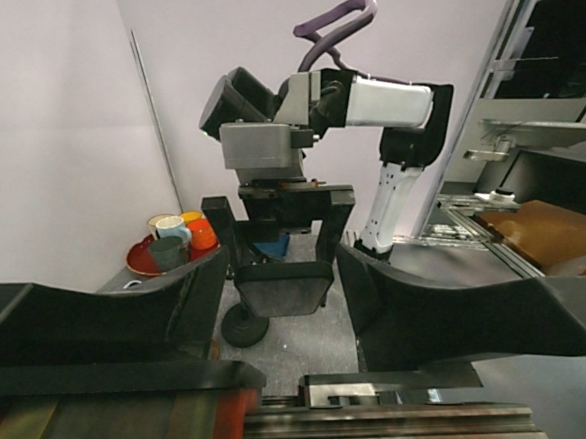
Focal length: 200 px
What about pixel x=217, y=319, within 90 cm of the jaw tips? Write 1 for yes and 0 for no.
1

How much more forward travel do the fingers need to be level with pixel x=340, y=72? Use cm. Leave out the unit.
18

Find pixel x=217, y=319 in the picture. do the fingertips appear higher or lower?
higher

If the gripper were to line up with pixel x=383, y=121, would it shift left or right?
right

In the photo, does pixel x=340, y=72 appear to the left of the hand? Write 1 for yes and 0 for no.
0

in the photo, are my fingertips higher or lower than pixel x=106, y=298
higher

